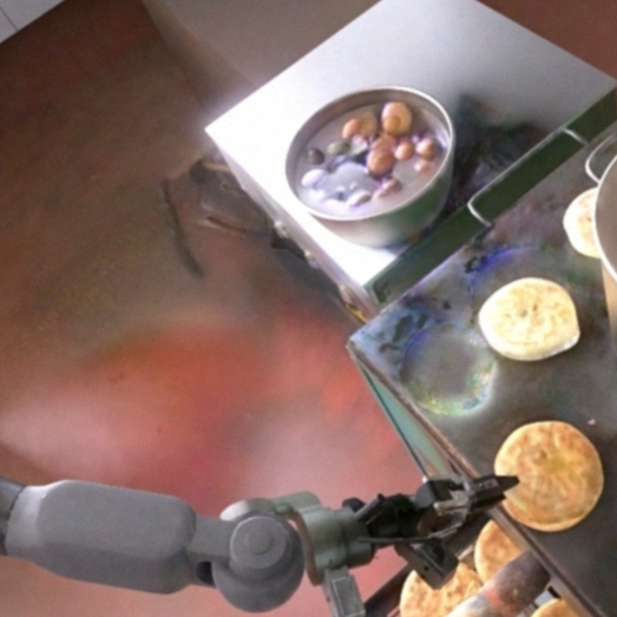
> How much jaw opening does the golden pie at <552, 477> require? Reply in plain English.
That'd be about 119 mm.
